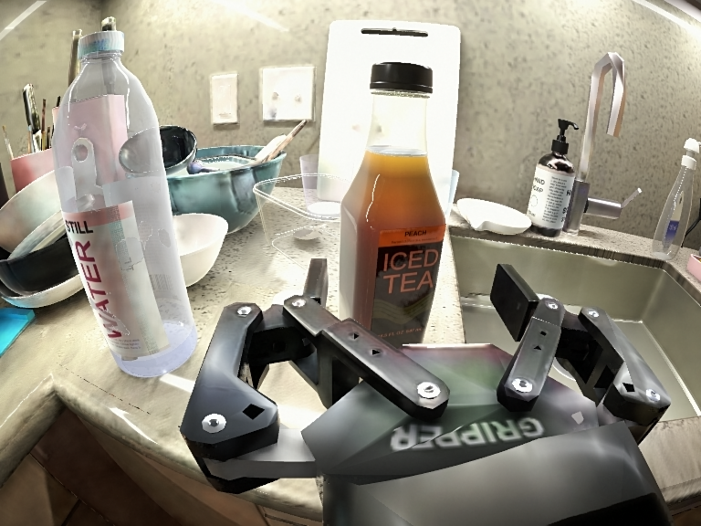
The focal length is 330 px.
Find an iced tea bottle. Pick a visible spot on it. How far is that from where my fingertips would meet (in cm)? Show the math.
Where the fingertips would meet: at (410, 267), depth ~ 17.1 cm
Iced tea bottle: at (381, 205), depth ~ 19.3 cm
Ahead = object depth - fingertip depth = 19.3 - 17.1 = 2.2 cm
Right of the fingertips ~ -1.3 cm
Down from the fingertips ~ -3.7 cm
Total distance = sqrt(ahead**2 + right**2 + down**2) = sqrt(2.2**2 + (-1.3)**2 + (-3.7)**2) = 4.5 cm
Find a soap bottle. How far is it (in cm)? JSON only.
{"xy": [548, 187], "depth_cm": 49.3}
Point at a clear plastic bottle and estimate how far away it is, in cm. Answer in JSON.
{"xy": [112, 236], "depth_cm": 16.7}
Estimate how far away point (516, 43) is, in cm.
48.8
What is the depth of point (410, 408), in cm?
7.1
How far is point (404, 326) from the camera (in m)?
0.237
